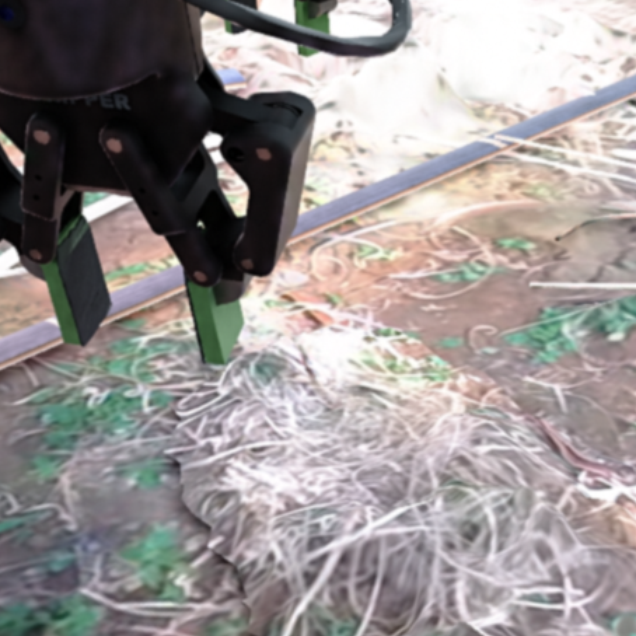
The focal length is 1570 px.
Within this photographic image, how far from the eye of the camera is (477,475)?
811 mm

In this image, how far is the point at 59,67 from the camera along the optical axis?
0.46 metres

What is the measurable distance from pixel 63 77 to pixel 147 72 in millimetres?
25

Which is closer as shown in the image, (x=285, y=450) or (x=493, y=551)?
(x=493, y=551)

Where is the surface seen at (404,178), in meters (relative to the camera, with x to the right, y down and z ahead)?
(0.069, -0.111, 1.256)

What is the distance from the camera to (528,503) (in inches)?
30.02

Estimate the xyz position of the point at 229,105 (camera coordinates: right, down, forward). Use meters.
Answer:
(-0.028, -0.066, 0.495)

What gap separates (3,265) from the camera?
1.11 metres

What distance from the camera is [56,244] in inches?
21.62

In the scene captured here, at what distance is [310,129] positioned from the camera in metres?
0.50

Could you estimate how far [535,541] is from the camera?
0.74 metres

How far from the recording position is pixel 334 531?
2.535 ft

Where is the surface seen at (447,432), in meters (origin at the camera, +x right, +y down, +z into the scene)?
(0.070, 0.062, 0.852)

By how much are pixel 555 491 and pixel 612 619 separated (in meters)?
0.10

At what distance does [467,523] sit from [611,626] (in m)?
0.09

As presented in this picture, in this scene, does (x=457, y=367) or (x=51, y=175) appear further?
(x=457, y=367)

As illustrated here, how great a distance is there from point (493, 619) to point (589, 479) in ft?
0.55

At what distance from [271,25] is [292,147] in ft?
0.34

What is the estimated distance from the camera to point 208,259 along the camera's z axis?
527 millimetres

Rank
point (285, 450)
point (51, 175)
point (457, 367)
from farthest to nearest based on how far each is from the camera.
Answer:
point (457, 367) → point (285, 450) → point (51, 175)

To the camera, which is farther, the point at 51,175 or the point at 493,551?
the point at 493,551

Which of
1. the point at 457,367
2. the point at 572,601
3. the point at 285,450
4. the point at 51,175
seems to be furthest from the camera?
the point at 457,367

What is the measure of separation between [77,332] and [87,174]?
7.6 cm
